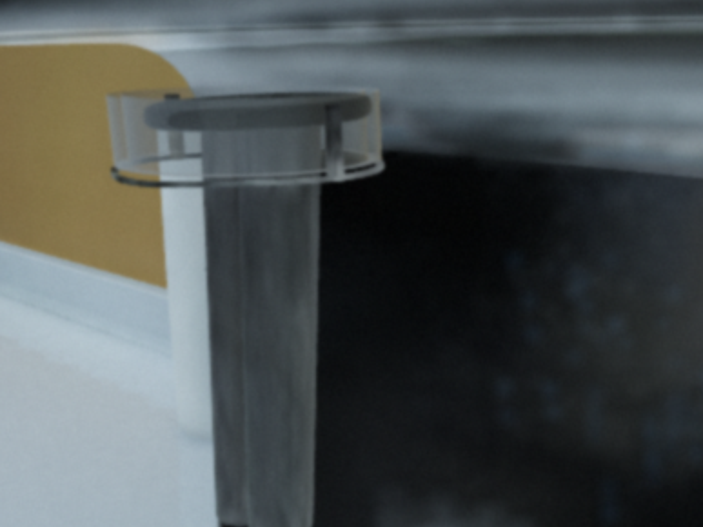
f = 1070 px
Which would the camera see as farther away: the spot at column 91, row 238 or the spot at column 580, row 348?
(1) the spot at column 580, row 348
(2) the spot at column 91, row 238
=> 2
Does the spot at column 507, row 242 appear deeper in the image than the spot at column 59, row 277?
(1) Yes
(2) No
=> 2
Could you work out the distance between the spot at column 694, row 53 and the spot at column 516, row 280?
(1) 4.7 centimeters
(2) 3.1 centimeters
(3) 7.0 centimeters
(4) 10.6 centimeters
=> 1
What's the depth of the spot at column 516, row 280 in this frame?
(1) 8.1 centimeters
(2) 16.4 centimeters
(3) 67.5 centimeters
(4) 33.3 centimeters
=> 2
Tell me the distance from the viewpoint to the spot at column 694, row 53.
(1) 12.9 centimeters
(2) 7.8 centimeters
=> 1
